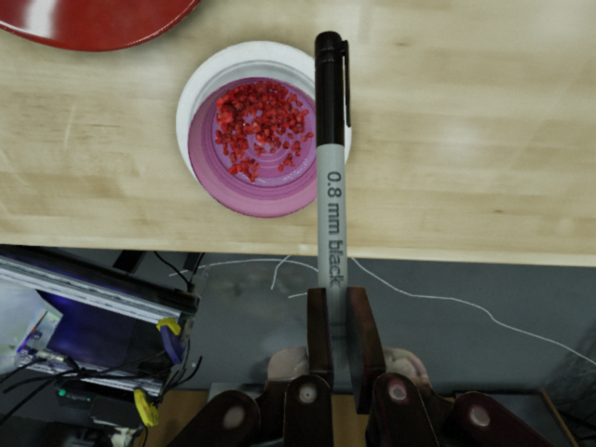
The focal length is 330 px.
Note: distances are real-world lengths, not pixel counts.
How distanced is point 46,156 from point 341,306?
344 millimetres

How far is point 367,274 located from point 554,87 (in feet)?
4.830

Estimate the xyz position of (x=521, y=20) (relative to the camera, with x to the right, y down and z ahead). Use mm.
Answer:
(177, -161, 262)

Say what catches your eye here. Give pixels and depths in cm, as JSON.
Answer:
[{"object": "red pebbles", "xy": [224, 117], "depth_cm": 26.9}]

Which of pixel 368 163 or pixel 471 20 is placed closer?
pixel 471 20

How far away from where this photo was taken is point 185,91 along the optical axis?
26.9 centimetres

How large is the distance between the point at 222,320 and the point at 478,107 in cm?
184.1

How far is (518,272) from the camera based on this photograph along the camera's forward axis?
5.615ft

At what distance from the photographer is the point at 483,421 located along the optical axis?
78 millimetres

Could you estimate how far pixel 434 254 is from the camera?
1.321 ft

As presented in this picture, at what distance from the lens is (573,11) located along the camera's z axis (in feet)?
0.849

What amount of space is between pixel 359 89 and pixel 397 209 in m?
0.136

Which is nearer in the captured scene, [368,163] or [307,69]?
[307,69]

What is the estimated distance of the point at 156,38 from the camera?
0.873 feet

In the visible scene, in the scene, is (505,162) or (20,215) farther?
(20,215)

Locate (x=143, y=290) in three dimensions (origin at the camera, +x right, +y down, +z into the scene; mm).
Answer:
(-293, 127, 629)

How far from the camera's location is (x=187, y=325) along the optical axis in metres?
0.666

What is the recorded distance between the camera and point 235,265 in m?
1.663
